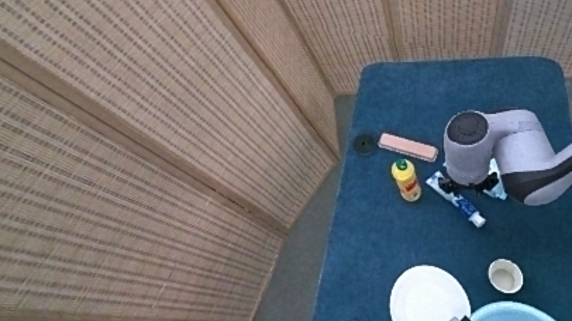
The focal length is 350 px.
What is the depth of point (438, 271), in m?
0.970
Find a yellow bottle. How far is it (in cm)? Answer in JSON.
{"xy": [409, 185], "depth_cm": 98.5}
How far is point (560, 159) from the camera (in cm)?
54.8
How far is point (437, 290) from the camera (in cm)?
93.0
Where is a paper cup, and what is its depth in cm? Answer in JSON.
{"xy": [498, 271], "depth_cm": 92.1}
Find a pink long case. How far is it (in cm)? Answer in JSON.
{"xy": [400, 144], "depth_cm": 118.9}
